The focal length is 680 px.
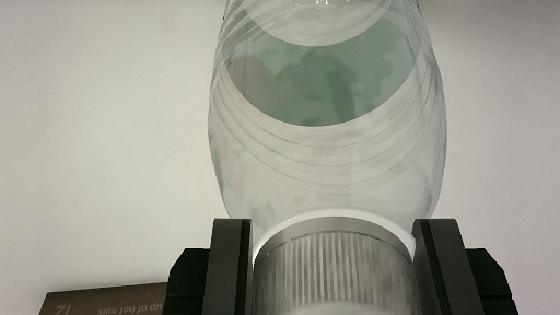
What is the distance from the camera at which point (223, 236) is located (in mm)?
116

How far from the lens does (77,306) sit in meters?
0.40

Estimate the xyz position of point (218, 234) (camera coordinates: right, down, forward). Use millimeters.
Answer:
(-11, 13, 117)

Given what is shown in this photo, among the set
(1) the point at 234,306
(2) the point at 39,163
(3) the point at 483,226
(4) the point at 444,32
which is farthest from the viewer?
(3) the point at 483,226

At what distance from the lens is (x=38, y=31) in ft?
0.97

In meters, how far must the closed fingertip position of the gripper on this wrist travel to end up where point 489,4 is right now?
0.20

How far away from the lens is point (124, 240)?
0.38 m

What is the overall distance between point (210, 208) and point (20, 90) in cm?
11.4

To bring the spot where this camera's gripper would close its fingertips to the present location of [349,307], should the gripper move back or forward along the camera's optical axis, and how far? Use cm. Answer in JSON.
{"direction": "back", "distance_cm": 2.0}

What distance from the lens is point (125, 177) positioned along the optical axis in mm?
352

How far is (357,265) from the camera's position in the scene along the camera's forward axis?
109 millimetres

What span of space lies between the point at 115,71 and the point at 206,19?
5.2cm

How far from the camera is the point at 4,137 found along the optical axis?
0.34m

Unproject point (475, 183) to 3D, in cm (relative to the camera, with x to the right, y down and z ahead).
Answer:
(10.1, 1.3, 34.9)

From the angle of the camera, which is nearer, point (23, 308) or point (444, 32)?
point (444, 32)

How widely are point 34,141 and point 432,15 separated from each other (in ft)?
0.66

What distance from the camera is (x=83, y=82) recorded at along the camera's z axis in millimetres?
314

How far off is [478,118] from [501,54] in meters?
0.04

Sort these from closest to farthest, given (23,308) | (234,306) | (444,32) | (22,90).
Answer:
1. (234,306)
2. (444,32)
3. (22,90)
4. (23,308)

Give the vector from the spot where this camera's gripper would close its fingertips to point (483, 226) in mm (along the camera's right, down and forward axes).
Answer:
(102, 16, 246)

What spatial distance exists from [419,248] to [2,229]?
318mm

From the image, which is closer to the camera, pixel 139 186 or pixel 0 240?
pixel 139 186

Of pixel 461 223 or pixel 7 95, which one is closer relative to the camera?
pixel 7 95

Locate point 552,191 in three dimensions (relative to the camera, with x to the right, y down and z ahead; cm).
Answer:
(14.2, 1.8, 35.2)

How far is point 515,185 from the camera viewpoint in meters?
0.35

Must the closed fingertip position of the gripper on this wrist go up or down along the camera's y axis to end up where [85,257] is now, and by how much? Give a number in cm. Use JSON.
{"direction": "down", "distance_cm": 3.6}

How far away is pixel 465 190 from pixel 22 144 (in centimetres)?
22.8
